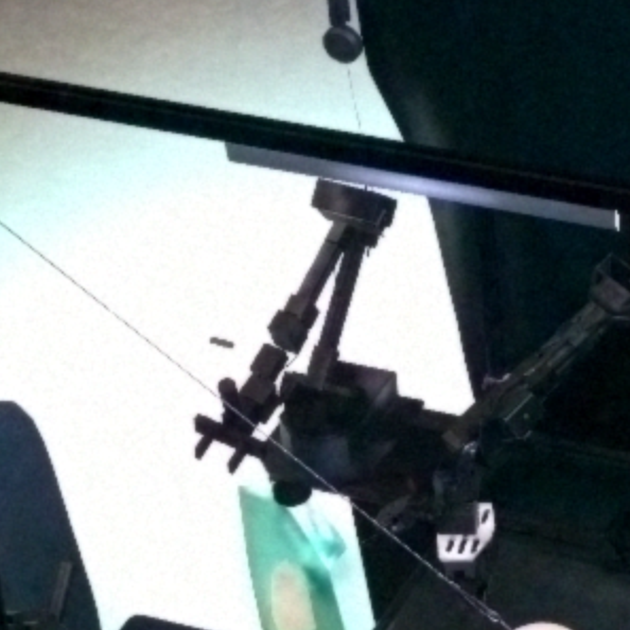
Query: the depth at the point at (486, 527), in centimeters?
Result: 444 cm
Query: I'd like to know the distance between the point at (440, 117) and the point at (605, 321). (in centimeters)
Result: 45 cm
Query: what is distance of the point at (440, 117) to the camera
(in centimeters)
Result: 472 cm
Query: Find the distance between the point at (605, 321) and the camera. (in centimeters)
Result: 439 cm
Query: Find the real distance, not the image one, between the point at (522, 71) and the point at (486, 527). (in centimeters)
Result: 58 cm
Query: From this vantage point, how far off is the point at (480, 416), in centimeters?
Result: 438 cm
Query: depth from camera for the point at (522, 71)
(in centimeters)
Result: 458 cm
